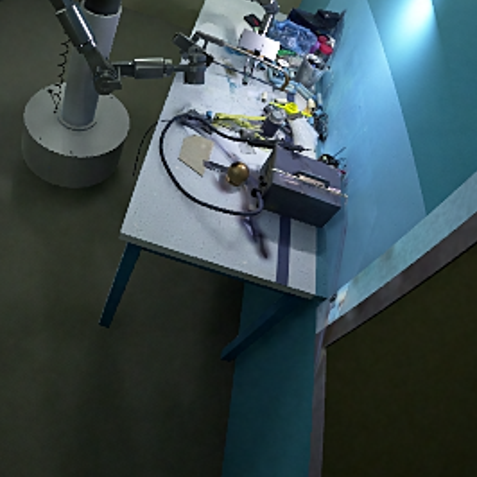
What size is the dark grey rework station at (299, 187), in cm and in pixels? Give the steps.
True span ≈ 28.7 cm
Edges: (260, 172), (342, 205)
Span in the image = √((342 - 260)² + (205 - 172)²) = 88 px
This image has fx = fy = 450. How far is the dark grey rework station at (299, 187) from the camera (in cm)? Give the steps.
Distance = focal length · true span / span in the image = 450 · 28.7 / 88 = 146.8 cm
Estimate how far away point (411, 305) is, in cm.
94.7
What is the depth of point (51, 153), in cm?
184.8
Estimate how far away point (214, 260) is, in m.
1.26
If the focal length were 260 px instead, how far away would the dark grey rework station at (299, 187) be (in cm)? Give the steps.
Distance = focal length · true span / span in the image = 260 · 28.7 / 88 = 84.8 cm
